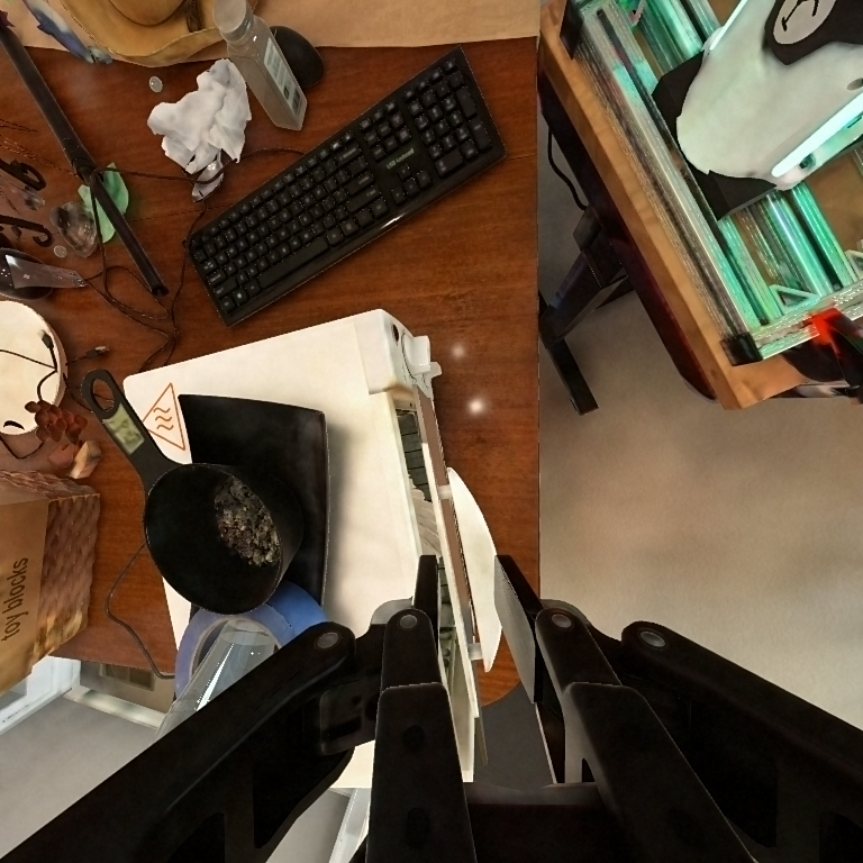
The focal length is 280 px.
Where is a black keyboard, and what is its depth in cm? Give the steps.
Pixel: (283, 245)
Opposite edges: (202, 282), (484, 99)
Size in the image = √((484 - 202)² + (282 - 99)²) = 336 px
Actual size ≈ 45.1 cm
Distance = focal length · actual size / size in the image = 280 · 45.1 / 336 = 37.6 cm
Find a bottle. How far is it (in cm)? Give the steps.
Pixel: (262, 74)
Opposite edges: (250, 89), (288, 64)
Size in the image = √((288 - 250)² + (89 - 64)²) = 45 px
Actual size ≈ 5.8 cm
Distance = focal length · actual size / size in the image = 280 · 5.8 / 45 = 36.1 cm
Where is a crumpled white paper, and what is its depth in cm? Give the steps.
Pixel: (210, 132)
Opposite edges: (168, 156), (247, 96)
Size in the image = √((247 - 168)² + (156 - 96)²) = 99 px
Actual size ≈ 14.5 cm
Distance = focal length · actual size / size in the image = 280 · 14.5 / 99 = 41.0 cm
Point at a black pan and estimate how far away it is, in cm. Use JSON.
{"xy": [194, 566], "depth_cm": 17.7}
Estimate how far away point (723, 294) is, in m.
0.336
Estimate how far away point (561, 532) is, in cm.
111.4
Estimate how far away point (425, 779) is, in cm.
3.5
